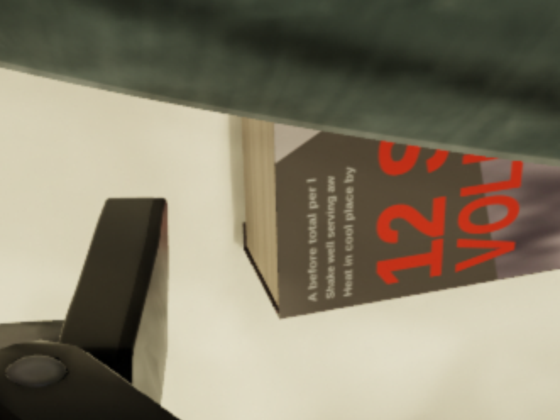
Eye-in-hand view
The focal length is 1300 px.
Do you think point (369, 49) or point (186, 200) is closer to the camera?
point (369, 49)
Nearer to camera: point (70, 249), or point (61, 346)?
point (61, 346)
Could you work out the distance between point (156, 14) and point (222, 0)?
approximately 0.7 cm
How far is point (186, 200) from point (369, 49)?
approximately 15.3 cm
